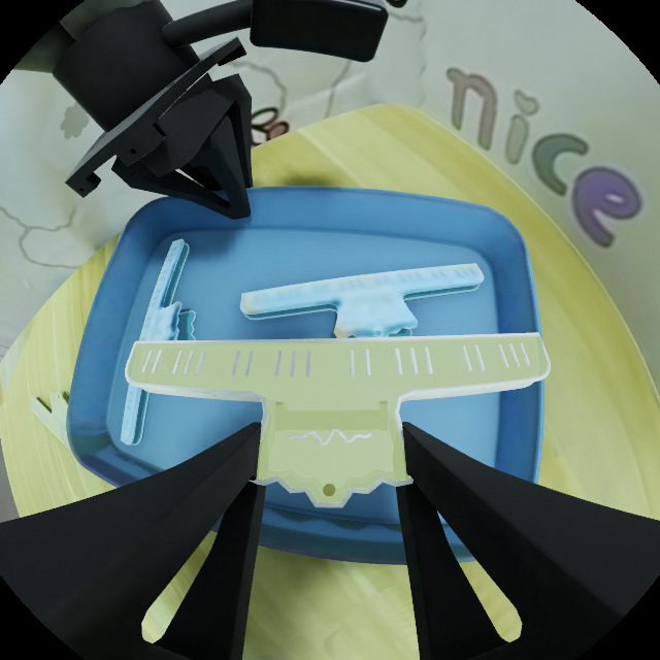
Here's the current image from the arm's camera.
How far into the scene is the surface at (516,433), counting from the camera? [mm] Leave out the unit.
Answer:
115
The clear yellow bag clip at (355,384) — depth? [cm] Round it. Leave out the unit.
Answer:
7
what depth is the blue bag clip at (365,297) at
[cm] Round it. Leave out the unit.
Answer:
15
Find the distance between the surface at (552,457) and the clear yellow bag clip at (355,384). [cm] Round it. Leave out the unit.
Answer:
15
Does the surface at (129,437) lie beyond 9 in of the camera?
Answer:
Nope
